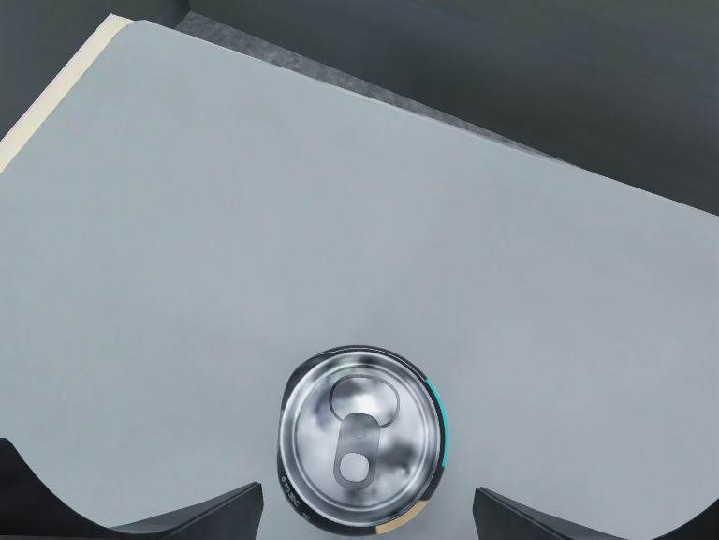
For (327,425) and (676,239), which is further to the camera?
(676,239)

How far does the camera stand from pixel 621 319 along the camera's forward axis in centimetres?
26.8

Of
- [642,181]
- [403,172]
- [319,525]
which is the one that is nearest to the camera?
[319,525]

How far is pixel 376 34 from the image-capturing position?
1.147m

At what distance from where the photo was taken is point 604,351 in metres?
0.261

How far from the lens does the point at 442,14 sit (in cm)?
100.3

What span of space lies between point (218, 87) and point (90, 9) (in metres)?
1.162

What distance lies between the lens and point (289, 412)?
0.144 meters

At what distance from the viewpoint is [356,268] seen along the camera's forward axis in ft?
0.927

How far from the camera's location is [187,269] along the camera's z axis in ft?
0.931

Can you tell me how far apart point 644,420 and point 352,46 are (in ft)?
4.103

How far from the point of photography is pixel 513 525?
0.353 ft

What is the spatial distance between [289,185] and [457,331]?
0.159 meters

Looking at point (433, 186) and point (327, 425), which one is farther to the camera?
point (433, 186)

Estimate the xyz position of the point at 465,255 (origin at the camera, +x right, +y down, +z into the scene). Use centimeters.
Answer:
(7.3, -1.0, 28.5)

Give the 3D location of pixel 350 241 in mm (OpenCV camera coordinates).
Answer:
(-6, -20, 290)

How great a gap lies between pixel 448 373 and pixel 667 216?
7.69 inches
